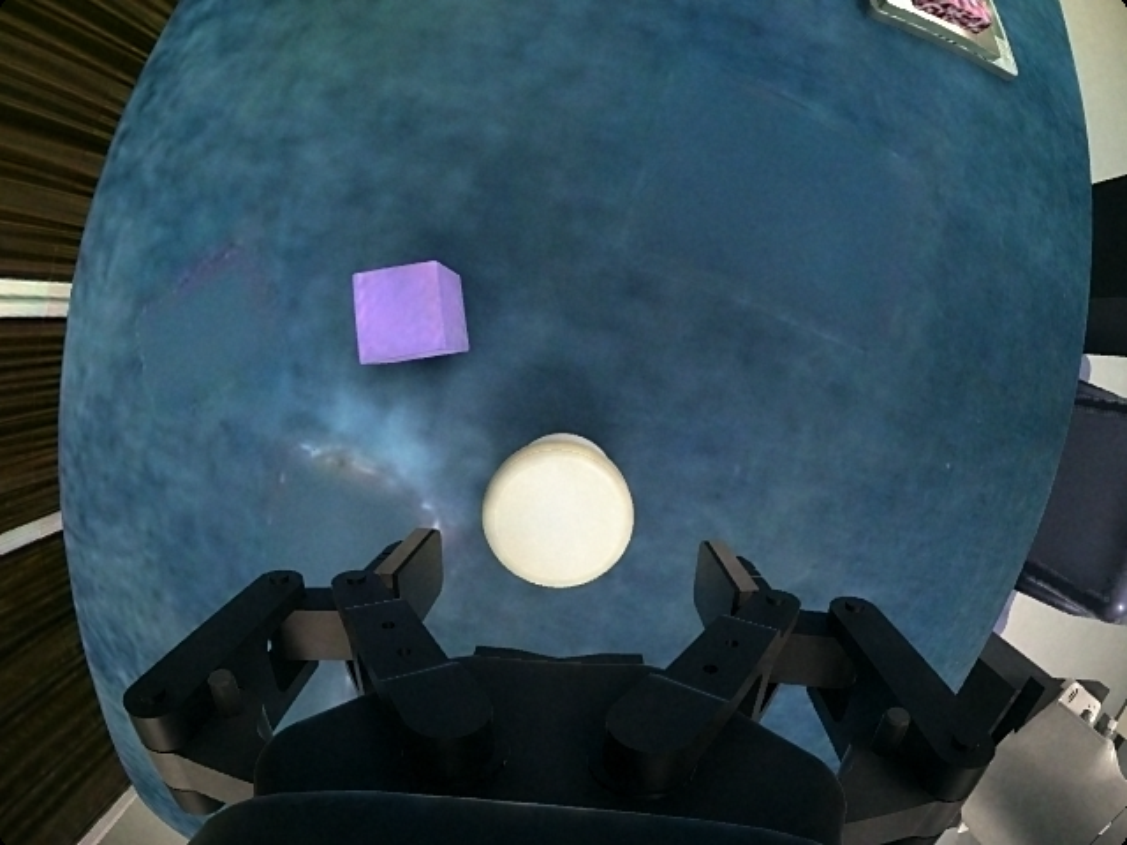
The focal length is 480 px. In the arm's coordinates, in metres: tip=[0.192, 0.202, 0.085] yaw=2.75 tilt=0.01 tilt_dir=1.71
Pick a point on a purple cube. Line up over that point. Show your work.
Purple cube: pixel (393, 333)
Where the gripper would land: (570, 539)
Error right in the picture ≈ -0.072 m
Error up in the picture ≈ 0.072 m
Picture right, in the arm's axes = (cos(yaw), sin(yaw)) = (cos(2.75), sin(2.75)) = (-0.924, 0.382)
Picture up, in the arm's axes = (-sin(yaw), cos(yaw)) = (-0.382, -0.924)
Move = error right × picture right + error up × picture up = -0.072 × (-0.924, 0.382) + 0.072 × (-0.382, -0.924) = (0.039, -0.094) m
New position = tip + move = (0.192, 0.202) + (0.039, -0.094) = (0.231, 0.108) m
Distance to move = √(0.039² + (-0.094)²) = 0.102 m
Lined up already (within 0.02 m)? 0.102 ≥ 0.02, so no
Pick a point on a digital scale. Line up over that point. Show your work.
Digital scale: pixel (923, 25)
Where the gripper would land: (570, 539)
Error right in the picture ≈ 0.204 m
Error up in the picture ≈ 0.283 m
Picture right, in the arm's axes = (cos(yaw), sin(yaw)) = (cos(2.75), sin(2.75)) = (-0.924, 0.382)
Picture up, in the arm's axes = (-sin(yaw), cos(yaw)) = (-0.382, -0.924)
Move = error right × picture right + error up × picture up = 0.204 × (-0.924, 0.382) + 0.283 × (-0.382, -0.924) = (-0.297, -0.184) m
New position = tip + move = (0.192, 0.202) + (-0.297, -0.184) = (-0.105, 0.018) m
Distance to move = √((-0.297)² + (-0.184)²) = 0.349 m
Lined up already (within 0.02 m)? 0.349 ≥ 0.02, so no
